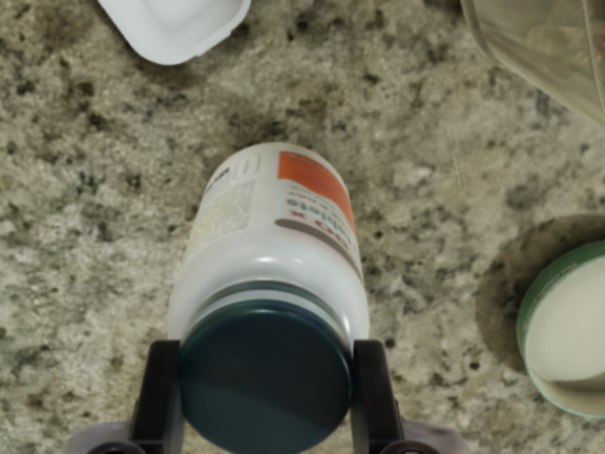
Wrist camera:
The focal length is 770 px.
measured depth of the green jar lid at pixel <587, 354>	317 millimeters
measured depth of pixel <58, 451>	329 millimeters
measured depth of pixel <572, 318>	311 millimeters
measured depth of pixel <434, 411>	328 millimeters
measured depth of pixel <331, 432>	173 millimeters
